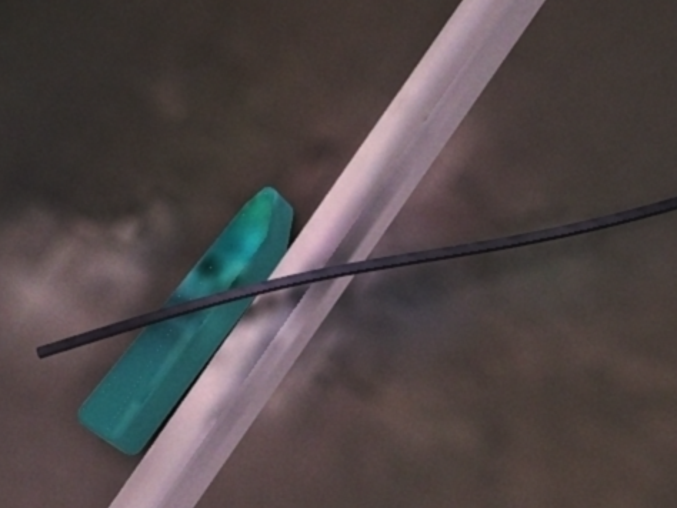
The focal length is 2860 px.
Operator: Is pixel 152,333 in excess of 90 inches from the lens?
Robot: No.
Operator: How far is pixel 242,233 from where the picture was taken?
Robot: Looks like 36 inches.
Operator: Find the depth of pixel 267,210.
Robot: I'd estimate 36 inches.
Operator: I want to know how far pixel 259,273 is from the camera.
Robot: About 37 inches.
